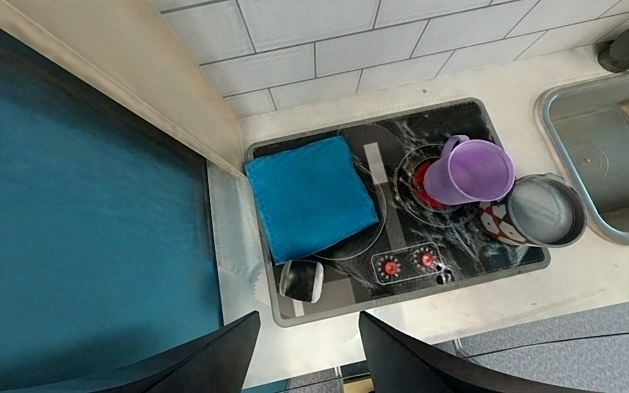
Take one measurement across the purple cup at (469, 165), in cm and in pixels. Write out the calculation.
True size ~ 5.1 cm
Edges: (469, 139), (469, 202)
Size in pixels = 202 - 139 = 63 px
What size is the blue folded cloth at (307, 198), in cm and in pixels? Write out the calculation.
True size ~ 10.9 cm
Edges: (259, 214), (361, 181)
Size in pixels = sqrt((361 - 259)**2 + (214 - 181)**2) = 107 px
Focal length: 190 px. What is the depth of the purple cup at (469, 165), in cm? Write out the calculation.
Distance from the camera = focal length * true size / size in pixels = 190 * 5.1 / 63 = 15.4 cm
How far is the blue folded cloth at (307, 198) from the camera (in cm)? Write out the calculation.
Distance from the camera = focal length * true size / size in pixels = 190 * 10.9 / 107 = 19.4 cm
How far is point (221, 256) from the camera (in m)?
0.194
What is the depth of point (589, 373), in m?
0.699
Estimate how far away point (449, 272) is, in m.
0.181
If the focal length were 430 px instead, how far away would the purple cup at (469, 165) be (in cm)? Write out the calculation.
Distance from the camera = focal length * true size / size in pixels = 430 * 5.1 / 63 = 34.8 cm
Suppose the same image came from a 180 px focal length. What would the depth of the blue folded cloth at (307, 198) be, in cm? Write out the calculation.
Distance from the camera = focal length * true size / size in pixels = 180 * 10.9 / 107 = 18.3 cm
